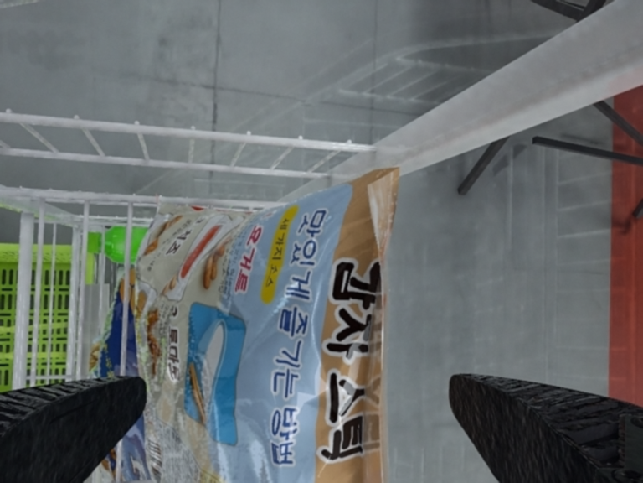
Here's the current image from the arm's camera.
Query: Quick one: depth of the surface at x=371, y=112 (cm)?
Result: approximately 132.3 cm
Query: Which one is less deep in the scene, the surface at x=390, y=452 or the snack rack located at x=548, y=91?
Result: the snack rack located at x=548, y=91
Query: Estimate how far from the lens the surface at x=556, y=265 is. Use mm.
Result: approximately 1451 mm
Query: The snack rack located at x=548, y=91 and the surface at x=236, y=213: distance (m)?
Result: approximately 0.121 m
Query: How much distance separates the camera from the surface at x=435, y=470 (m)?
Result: approximately 1.332 m
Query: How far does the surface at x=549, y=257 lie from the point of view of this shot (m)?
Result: approximately 1.446 m
